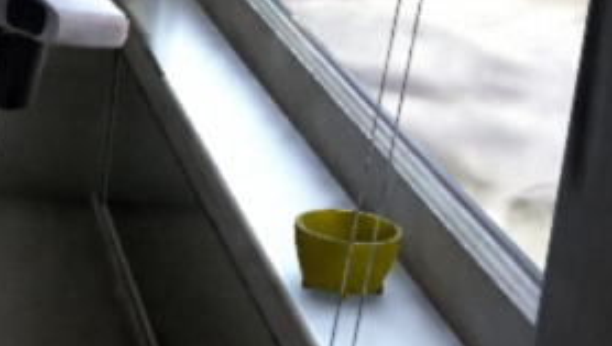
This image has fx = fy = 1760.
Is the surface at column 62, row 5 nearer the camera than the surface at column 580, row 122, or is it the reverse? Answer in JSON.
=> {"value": "surface at column 580, row 122"}
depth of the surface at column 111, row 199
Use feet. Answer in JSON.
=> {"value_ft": 6.1}
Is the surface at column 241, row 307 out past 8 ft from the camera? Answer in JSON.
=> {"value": false}
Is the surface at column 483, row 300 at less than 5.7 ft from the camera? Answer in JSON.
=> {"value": true}
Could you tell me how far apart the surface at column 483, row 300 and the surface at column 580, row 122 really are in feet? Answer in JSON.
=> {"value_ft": 0.8}
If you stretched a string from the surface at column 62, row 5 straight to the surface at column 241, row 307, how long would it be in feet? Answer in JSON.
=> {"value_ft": 0.9}
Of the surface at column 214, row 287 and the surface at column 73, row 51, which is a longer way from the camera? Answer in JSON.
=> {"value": "surface at column 73, row 51"}
